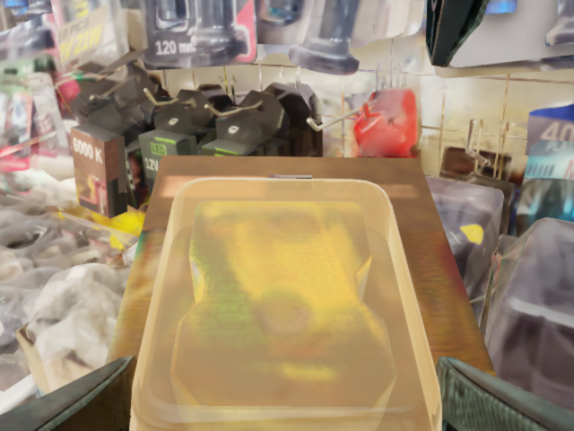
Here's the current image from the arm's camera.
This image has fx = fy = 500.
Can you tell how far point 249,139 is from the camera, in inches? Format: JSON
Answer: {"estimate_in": 18.2}
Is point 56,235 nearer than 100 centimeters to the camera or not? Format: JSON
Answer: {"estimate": true}
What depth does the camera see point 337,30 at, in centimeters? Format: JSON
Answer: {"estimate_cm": 35.2}
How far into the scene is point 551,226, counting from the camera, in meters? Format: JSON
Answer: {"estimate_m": 0.277}
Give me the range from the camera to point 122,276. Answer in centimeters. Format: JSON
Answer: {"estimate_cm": 59.4}
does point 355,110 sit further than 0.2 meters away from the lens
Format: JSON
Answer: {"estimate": true}
